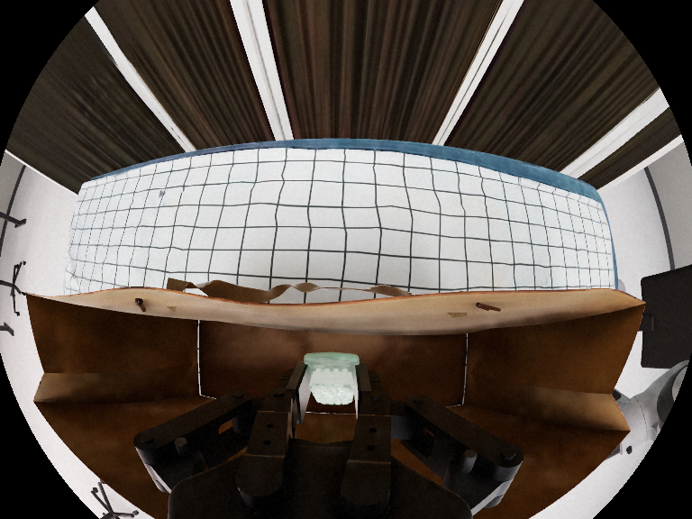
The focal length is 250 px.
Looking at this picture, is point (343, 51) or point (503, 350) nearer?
point (503, 350)

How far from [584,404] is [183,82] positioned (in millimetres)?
940

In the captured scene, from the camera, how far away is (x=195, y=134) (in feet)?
2.527

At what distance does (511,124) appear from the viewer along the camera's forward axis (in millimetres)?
561

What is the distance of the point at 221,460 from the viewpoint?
0.069m

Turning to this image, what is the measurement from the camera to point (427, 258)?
1.117ft

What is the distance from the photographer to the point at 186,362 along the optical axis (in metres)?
0.234

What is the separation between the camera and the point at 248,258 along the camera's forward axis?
33.8 cm

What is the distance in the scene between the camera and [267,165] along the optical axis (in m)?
0.371

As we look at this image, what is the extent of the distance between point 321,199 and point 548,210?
1.417 ft

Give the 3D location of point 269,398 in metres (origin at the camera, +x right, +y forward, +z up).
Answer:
(-0.034, 0.093, -0.061)

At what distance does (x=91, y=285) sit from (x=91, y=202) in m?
0.220

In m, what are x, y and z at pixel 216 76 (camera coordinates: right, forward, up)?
(-0.318, 0.430, 0.451)

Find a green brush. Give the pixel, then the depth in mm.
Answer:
(340,390), 134 mm

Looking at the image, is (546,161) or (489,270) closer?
(489,270)

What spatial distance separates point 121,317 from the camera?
0.167 m

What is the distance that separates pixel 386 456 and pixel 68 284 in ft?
2.317

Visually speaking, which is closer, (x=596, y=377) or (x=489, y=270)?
(x=596, y=377)
